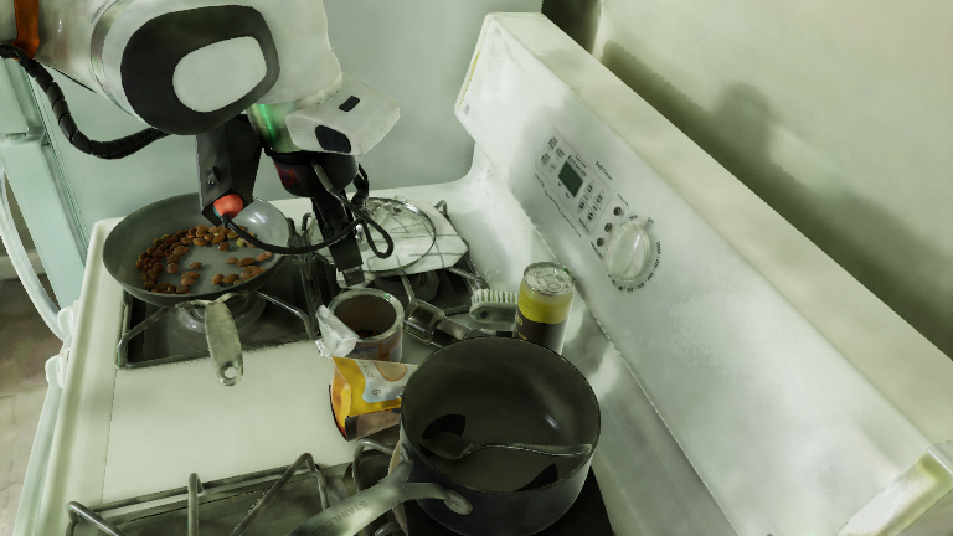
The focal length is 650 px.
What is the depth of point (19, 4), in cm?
45.6
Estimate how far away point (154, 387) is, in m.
0.70
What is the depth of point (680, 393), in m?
0.53
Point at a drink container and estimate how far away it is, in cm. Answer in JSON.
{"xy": [531, 319], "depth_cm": 66.3}
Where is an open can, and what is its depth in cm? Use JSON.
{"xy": [345, 343], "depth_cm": 67.7}
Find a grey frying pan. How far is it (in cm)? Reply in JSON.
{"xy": [139, 232], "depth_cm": 80.5}
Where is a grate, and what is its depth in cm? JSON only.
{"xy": [367, 442], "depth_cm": 62.2}
